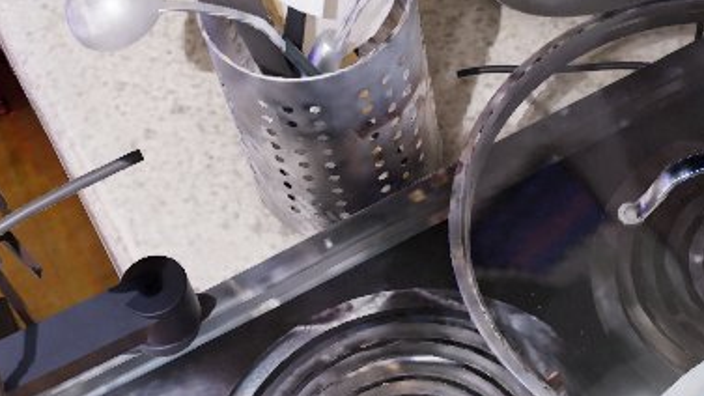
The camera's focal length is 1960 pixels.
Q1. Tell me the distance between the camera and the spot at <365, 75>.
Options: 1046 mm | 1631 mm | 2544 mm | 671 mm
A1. 1046 mm

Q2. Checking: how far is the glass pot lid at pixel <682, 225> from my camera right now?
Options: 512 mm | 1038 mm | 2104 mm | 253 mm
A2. 1038 mm

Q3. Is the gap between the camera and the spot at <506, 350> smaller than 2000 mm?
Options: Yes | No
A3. Yes

